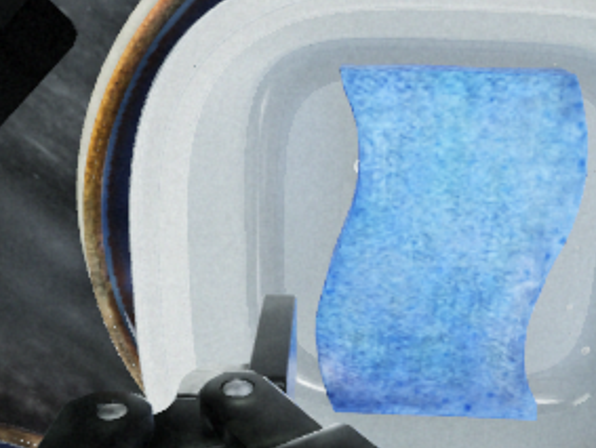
Would you say the point at (x=47, y=137) is behind the point at (x=514, y=303), depth-wise, from the camera's view? Write 1 for yes and 0 for no. Answer: 1
Tell me how far it is between the blue sponge at (x=394, y=320) and the point at (x=125, y=213). (Unit: millimeters) Tell me briefly. Answer: Estimated: 98mm.
Give the depth of the point at (x=114, y=127) relative to the camera. (Unit: millimeters) Tell me briefly. Answer: 238mm, roughly.
which is deeper the point at (x=538, y=167) or the point at (x=91, y=211)
Answer in a sentence. Answer: The point at (x=91, y=211) is further away.
